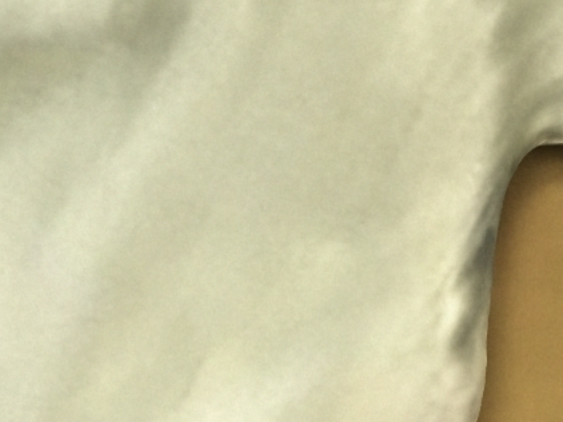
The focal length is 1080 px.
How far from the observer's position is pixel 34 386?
0.516 ft

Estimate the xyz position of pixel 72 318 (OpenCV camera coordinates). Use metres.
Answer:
(-0.031, 0.016, 0.157)

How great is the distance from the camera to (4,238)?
0.16m

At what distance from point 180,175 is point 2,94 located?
3.1 centimetres

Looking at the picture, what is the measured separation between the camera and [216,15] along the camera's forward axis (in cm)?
15.5

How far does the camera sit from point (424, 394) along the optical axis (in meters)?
0.16

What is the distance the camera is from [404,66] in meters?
0.16

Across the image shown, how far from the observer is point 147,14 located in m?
0.16

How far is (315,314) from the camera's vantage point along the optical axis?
16.0 cm

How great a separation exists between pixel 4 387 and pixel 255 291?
0.04 meters

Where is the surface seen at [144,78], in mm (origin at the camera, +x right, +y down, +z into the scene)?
(-20, -19, 157)

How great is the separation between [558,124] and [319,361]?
2.17 inches

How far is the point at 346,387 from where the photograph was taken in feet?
0.52

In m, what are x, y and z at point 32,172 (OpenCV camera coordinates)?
(-0.038, -0.006, 0.163)

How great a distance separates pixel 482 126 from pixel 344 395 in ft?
0.15

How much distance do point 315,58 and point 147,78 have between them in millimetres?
24

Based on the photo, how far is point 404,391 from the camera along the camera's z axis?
0.526ft
